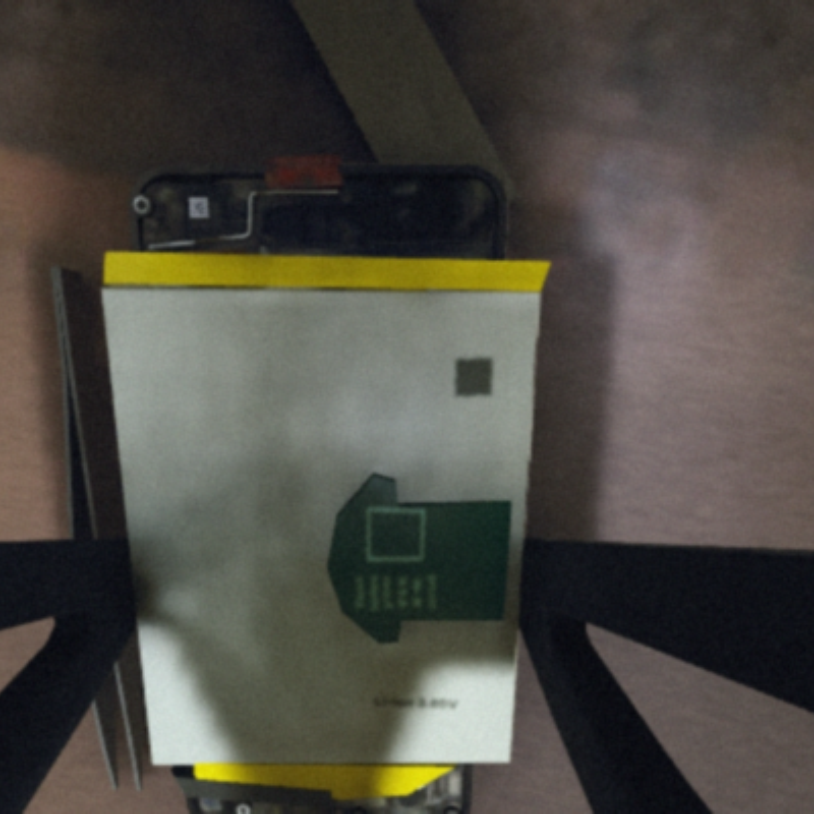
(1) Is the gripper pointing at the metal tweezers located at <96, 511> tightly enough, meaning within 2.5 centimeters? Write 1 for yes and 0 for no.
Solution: 0
